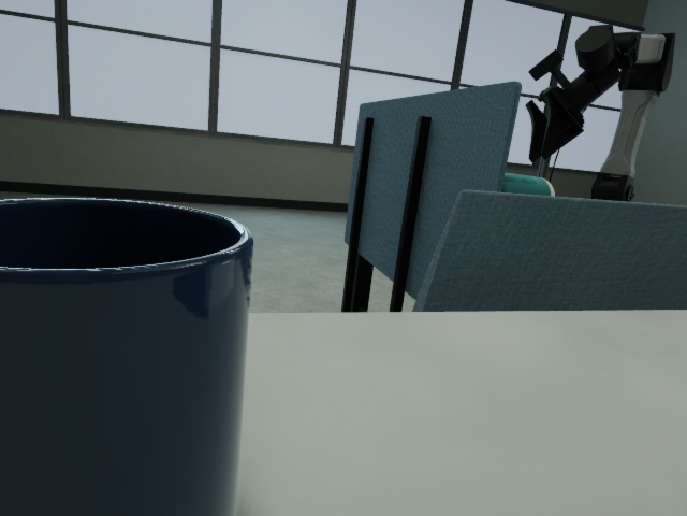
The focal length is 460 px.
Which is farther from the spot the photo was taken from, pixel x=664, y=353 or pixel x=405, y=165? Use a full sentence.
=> Depth comparison of pixel x=664, y=353 and pixel x=405, y=165: the farther is pixel x=405, y=165.
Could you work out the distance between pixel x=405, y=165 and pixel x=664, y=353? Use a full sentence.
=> The distance from pixel x=405, y=165 to pixel x=664, y=353 is 0.710 metres.
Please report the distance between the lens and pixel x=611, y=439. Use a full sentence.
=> Measured from the camera, pixel x=611, y=439 is 0.219 metres away.
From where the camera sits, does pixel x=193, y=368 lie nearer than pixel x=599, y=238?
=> Yes
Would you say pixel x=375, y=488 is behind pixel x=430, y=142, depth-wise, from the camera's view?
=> No
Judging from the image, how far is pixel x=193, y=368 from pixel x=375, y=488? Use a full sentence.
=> The distance separating pixel x=193, y=368 and pixel x=375, y=488 is roughly 0.103 metres.
